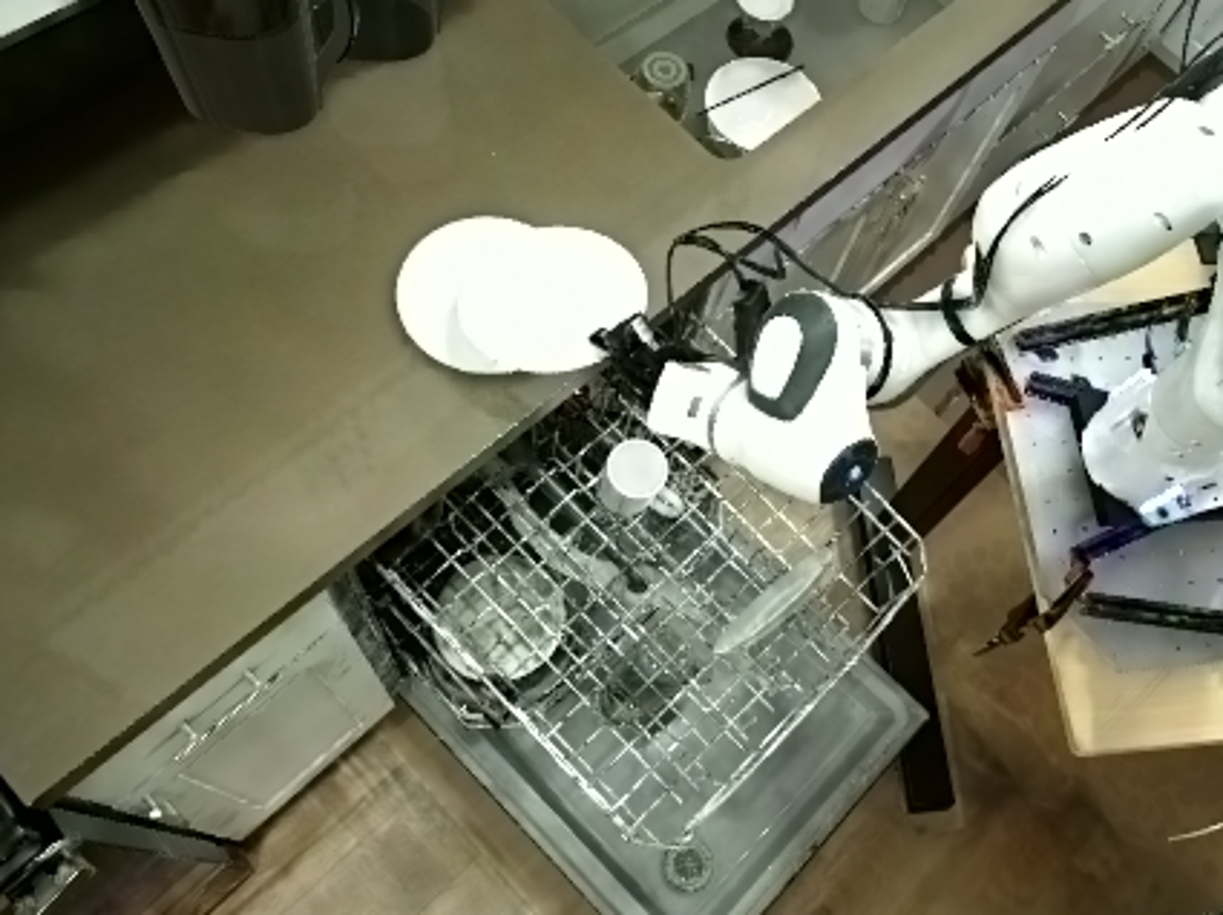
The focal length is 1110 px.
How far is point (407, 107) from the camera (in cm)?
135.7
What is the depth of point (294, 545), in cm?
112.3
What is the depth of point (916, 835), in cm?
202.1
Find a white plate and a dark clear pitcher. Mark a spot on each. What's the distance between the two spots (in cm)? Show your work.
White plate: pixel (545, 271), depth ~ 122.9 cm
Dark clear pitcher: pixel (228, 44), depth ~ 116.4 cm
Difference across the image ~ 39.2 cm
Depth difference = 122.9 - 116.4 = 6.5 cm
Total distance = sqrt(difference across the image**2 + depth difference**2) = sqrt(39.2**2 + 6.5**2) = 39.7 cm
